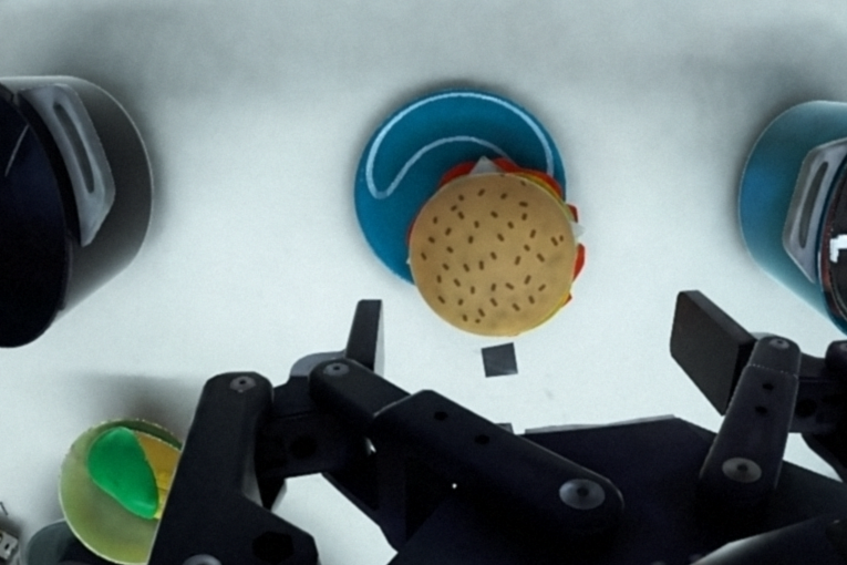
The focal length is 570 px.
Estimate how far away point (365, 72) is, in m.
0.257
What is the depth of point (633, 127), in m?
0.271
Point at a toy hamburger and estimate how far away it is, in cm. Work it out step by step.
Position in the image: (502, 214)
Endpoints: (465, 332), (524, 169)
Apparent span = sqrt((524 - 465)^2 + (332 - 169)^2) = 173 px
Actual span ≈ 6.8 cm
Distance = focal length * actual span / apparent span = 570 * 6.8 / 173 = 22.4 cm
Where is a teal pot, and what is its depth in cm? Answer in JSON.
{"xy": [786, 152], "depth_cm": 23.9}
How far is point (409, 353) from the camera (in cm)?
29.6
